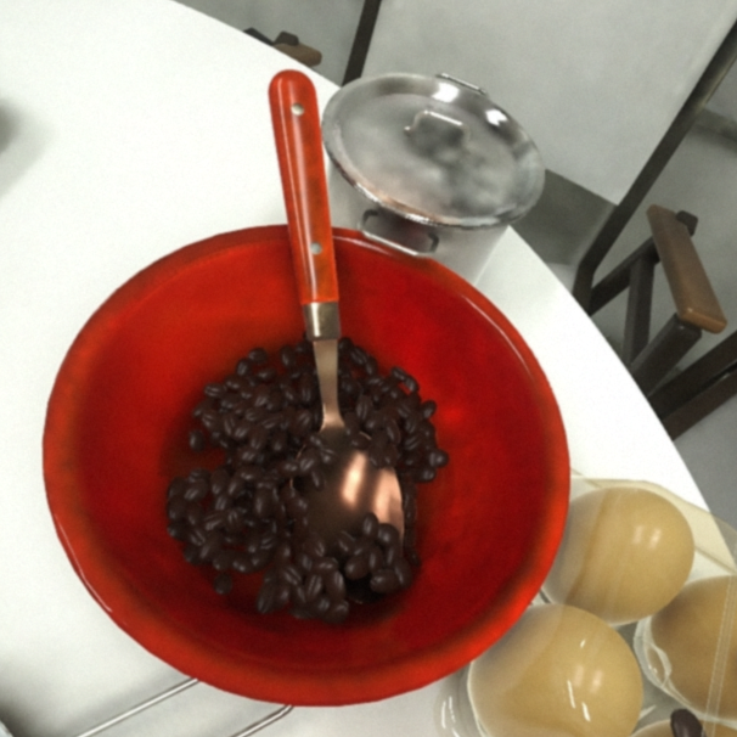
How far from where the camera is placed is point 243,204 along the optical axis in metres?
0.30

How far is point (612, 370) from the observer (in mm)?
293

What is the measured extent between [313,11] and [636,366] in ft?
2.43

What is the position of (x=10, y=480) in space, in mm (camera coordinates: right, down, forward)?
(-127, 40, 206)

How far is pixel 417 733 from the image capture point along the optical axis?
0.19 metres

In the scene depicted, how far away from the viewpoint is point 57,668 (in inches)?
7.06

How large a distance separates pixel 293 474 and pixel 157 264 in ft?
0.28

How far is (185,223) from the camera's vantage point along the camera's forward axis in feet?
0.94

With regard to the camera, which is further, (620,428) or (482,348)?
(620,428)

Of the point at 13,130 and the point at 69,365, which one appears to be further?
the point at 13,130

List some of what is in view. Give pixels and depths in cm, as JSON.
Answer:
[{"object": "metal cookware", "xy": [495, 163], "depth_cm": 25.3}]

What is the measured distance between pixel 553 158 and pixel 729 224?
34.9 cm

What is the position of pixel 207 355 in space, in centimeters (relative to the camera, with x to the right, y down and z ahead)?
(-6.3, -0.5, 22.7)

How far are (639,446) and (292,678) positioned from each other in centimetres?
20.0

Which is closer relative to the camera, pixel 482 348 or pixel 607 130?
pixel 482 348

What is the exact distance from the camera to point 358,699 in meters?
0.14

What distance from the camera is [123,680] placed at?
181mm

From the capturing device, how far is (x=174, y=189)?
0.974 ft
